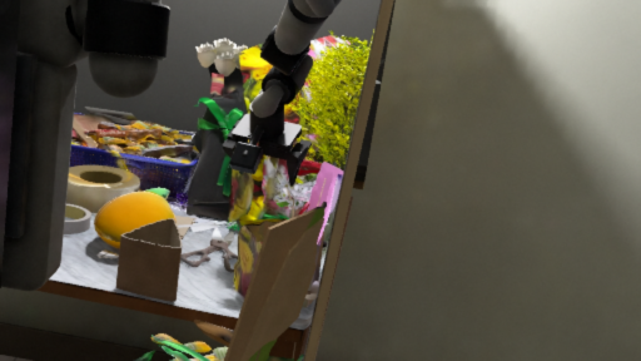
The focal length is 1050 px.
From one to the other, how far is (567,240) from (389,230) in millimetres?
435

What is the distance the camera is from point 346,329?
270.4 centimetres

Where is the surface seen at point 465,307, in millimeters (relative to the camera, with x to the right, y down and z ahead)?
(364, 320, 2656)

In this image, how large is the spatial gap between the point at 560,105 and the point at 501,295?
49.8 cm

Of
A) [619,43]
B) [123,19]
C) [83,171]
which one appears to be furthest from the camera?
[619,43]

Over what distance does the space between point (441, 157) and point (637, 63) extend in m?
0.51

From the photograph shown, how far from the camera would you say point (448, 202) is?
2.59 meters

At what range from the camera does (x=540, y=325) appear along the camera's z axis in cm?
264.9

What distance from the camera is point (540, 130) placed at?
2.52m

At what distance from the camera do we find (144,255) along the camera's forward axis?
5.184 ft

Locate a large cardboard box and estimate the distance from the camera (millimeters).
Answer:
[267,305], 1327 millimeters

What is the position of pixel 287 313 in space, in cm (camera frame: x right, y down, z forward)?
(-4.5, 18.1, 143.4)

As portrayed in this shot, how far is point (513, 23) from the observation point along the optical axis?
2.45m

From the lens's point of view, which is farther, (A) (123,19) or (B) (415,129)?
(B) (415,129)

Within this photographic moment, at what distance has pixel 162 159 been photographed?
203.5 cm

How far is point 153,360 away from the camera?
277.1 cm

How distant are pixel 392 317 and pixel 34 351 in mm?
955

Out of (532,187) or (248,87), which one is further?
(532,187)
